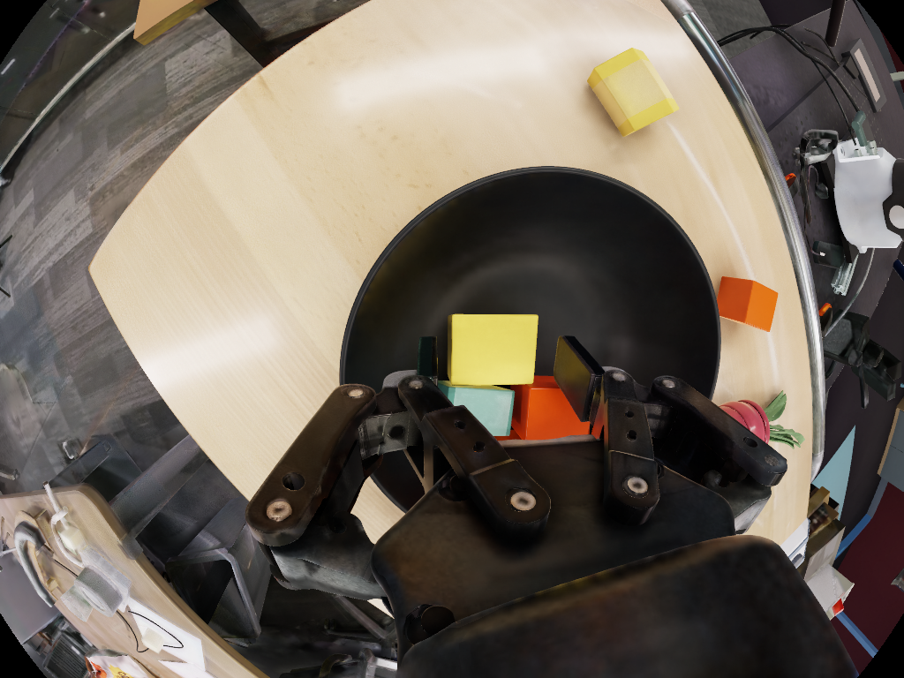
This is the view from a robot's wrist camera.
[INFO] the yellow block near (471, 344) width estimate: 4.0 cm
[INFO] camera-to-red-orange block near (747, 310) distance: 17.3 cm
